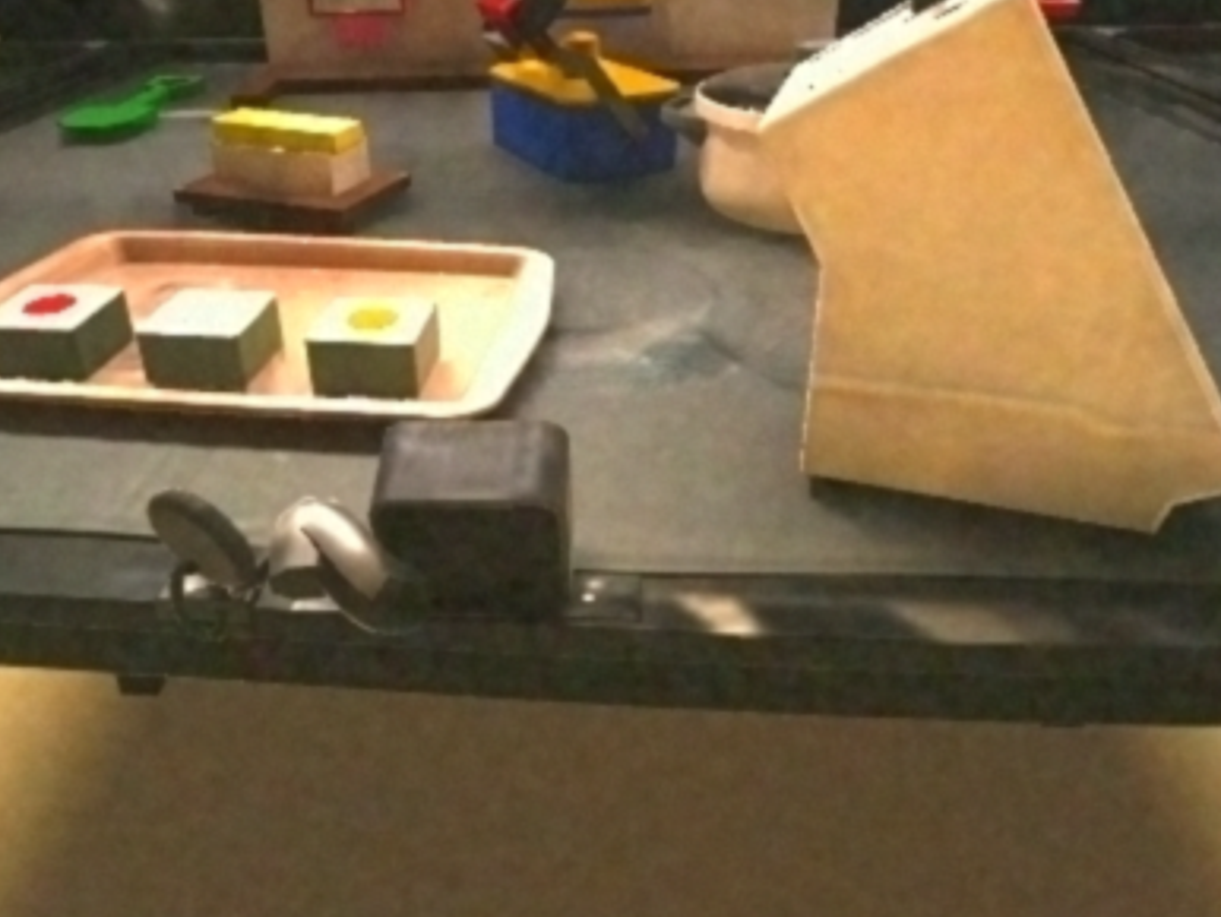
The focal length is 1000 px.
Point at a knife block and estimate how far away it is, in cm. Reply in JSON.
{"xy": [963, 109], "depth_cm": 22.8}
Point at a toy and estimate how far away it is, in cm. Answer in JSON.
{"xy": [567, 131], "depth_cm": 54.4}
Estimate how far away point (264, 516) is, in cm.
28.0
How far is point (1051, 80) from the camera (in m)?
0.220
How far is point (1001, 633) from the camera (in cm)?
23.3
